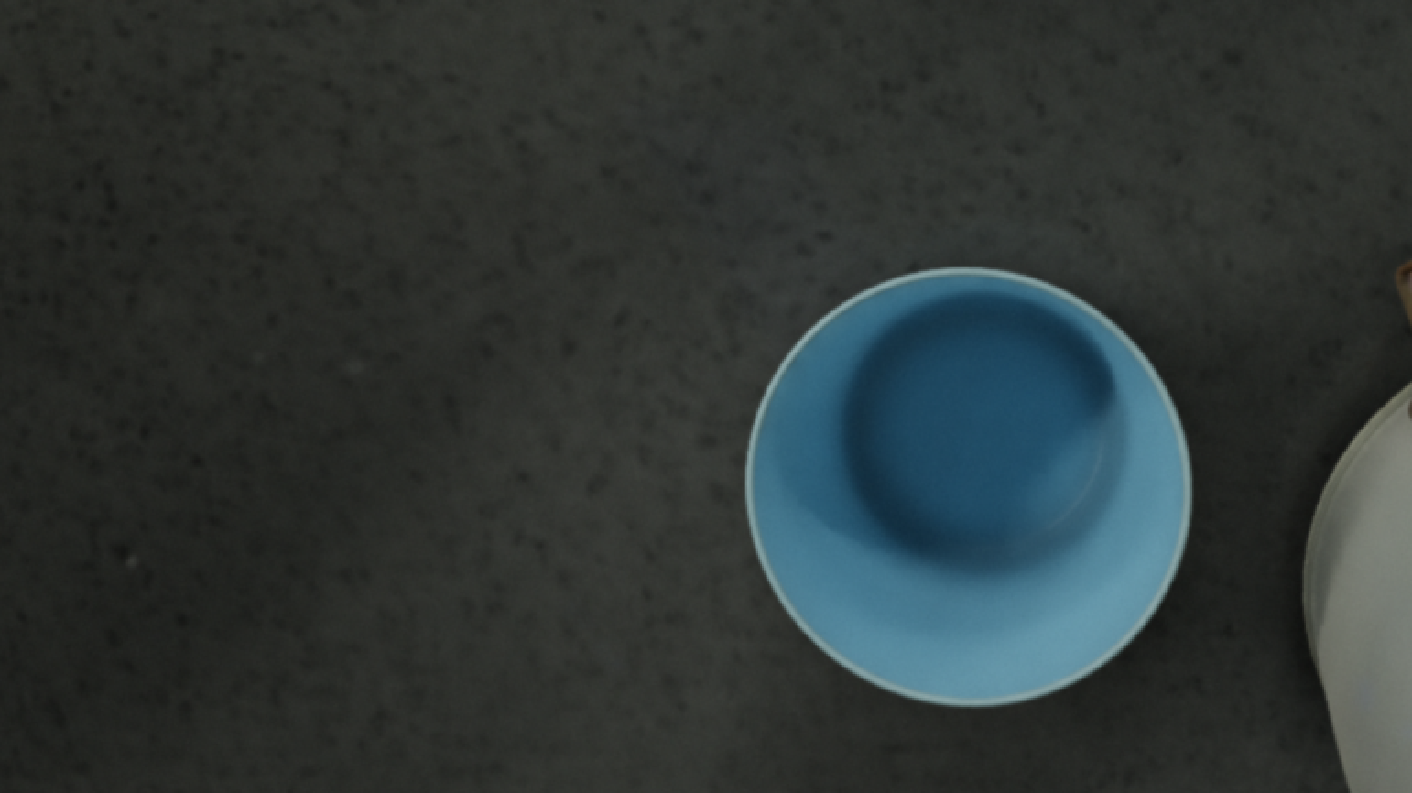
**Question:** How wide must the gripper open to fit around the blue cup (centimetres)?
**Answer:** roughly 8 centimetres

